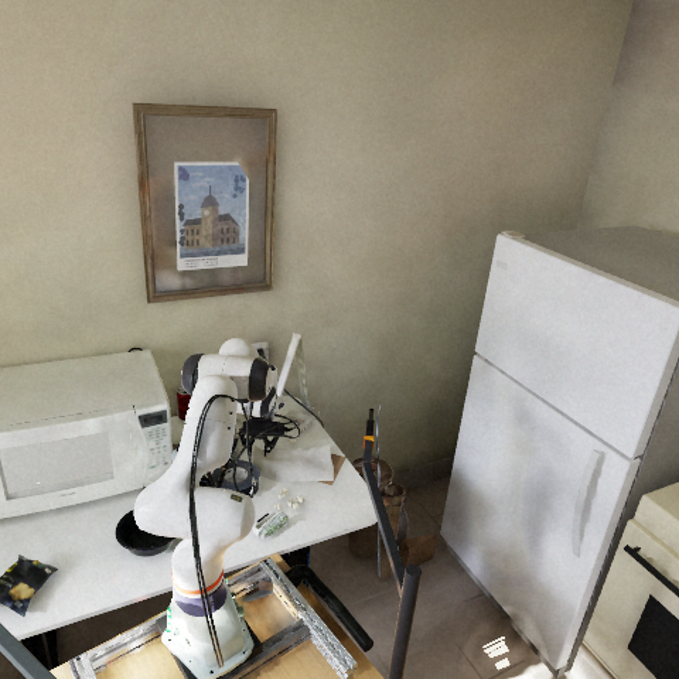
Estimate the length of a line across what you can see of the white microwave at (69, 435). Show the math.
Actual span: about 47.7 cm
Opposite edges: (57, 360), (80, 502)
Apparent span = sqrt((80 - 57)^2 + (502 - 360)^2) = 144 px
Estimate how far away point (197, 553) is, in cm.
107.3
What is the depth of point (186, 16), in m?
1.685
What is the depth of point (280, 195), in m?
2.057
